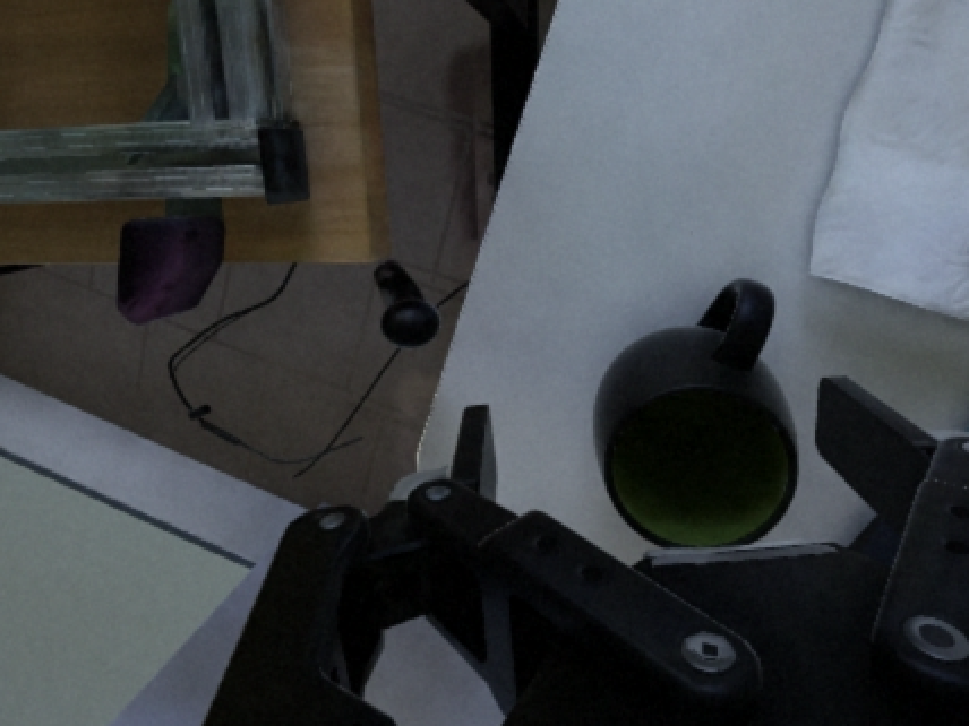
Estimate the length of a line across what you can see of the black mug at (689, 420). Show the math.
Actual size ≈ 9.3 cm
Edges: (593, 436), (787, 404)
Size in pixels = √((787 − 593)² + (436 − 404)²) = 197 px
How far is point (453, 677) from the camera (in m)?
1.017
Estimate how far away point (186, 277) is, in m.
0.329
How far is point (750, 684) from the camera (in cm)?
6.4
